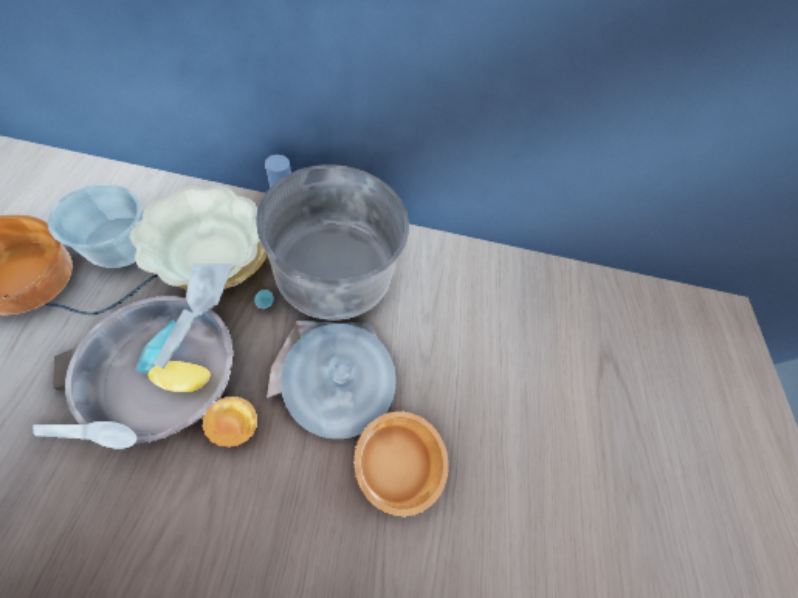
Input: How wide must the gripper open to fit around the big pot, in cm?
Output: 11.7
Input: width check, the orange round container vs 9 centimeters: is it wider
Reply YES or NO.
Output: NO
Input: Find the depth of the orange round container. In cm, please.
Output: 26.7
